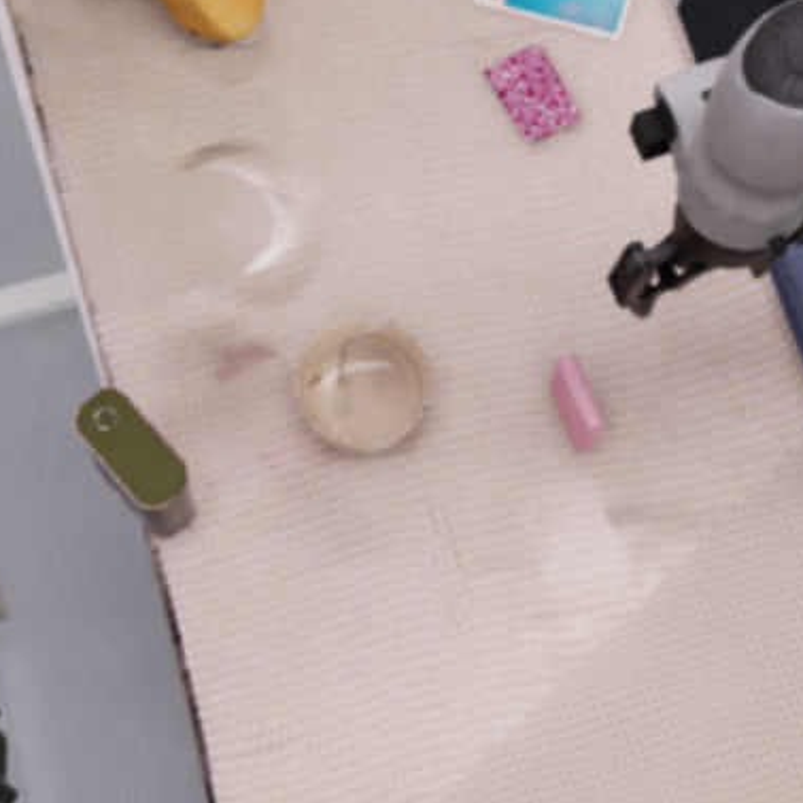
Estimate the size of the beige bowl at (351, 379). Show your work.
Real size ≈ 12.1 cm
Edge pixels: (314, 430), (409, 335)
Size in pixels = √((409 − 314)² + (430 − 335)²) = 134 px
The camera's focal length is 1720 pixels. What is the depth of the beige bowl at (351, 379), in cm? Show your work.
Depth = focal length × real size / size in pixels = 1720 × 12.1 / 134 = 155.3 cm
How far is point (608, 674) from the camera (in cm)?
149.0
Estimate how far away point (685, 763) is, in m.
1.468
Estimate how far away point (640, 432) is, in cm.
153.8
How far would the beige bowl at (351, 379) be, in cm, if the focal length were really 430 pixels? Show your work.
Depth = focal length × real size / size in pixels = 430 × 12.1 / 134 = 38.8 cm
